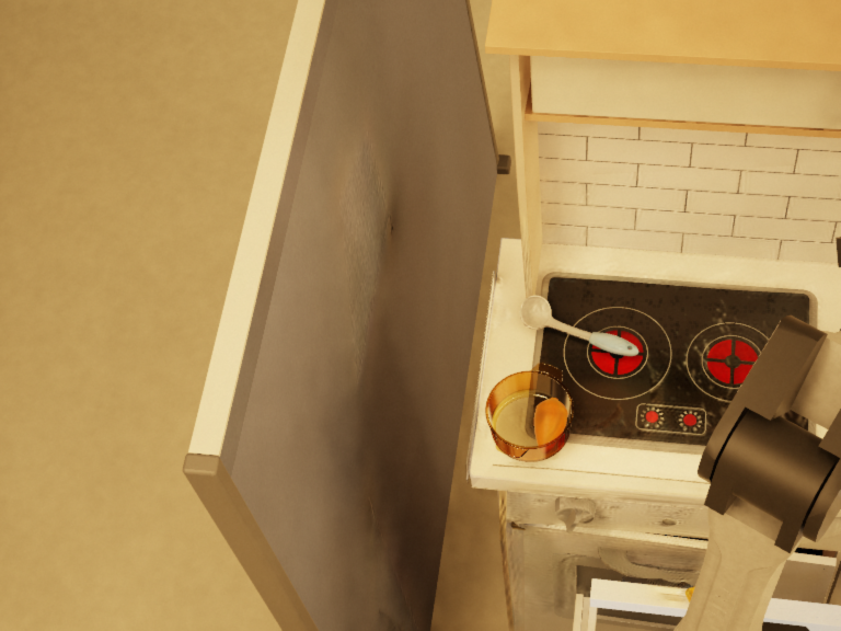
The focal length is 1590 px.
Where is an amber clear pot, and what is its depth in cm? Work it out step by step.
Pixel: (516, 394)
Edges: (515, 373), (547, 458)
Size in pixels = sqrt((547 - 515)**2 + (458 - 373)**2) = 91 px
Physical size ~ 8.9 cm
Depth = focal length * physical size / size in pixels = 1590 * 8.9 / 91 = 155.5 cm
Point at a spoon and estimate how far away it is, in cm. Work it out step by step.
Pixel: (530, 317)
Edges: (521, 305), (618, 354)
Size in pixels = sqrt((618 - 521)**2 + (354 - 305)**2) = 109 px
Physical size ~ 11.1 cm
Depth = focal length * physical size / size in pixels = 1590 * 11.1 / 109 = 161.9 cm
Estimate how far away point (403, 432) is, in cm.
195.8
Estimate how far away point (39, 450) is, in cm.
238.1
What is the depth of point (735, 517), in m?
1.08
